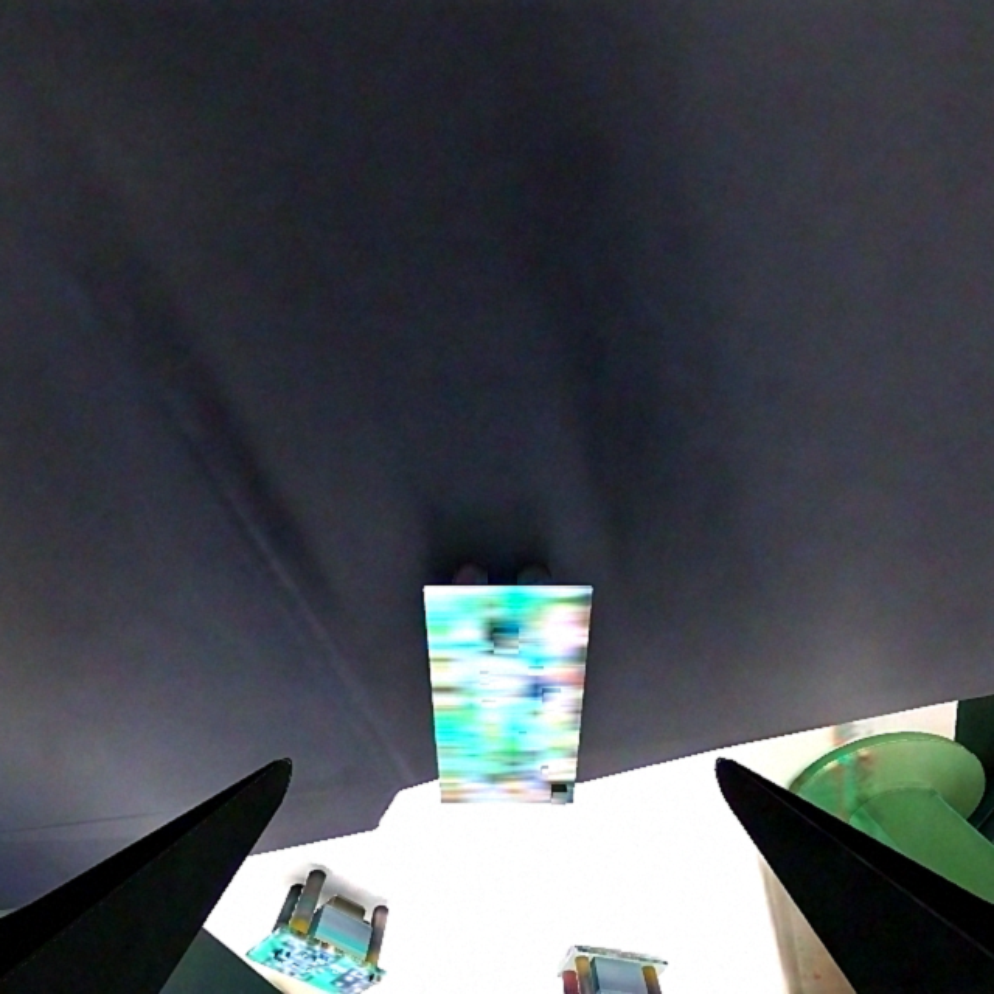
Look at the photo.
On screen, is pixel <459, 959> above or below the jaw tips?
Below.
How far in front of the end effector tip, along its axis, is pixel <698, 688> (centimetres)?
About 4cm.
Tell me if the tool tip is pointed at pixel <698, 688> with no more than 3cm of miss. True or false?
False.
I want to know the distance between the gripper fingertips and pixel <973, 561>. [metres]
About 0.13m.
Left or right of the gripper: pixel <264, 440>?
Left.
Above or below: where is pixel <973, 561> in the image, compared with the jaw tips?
Above.
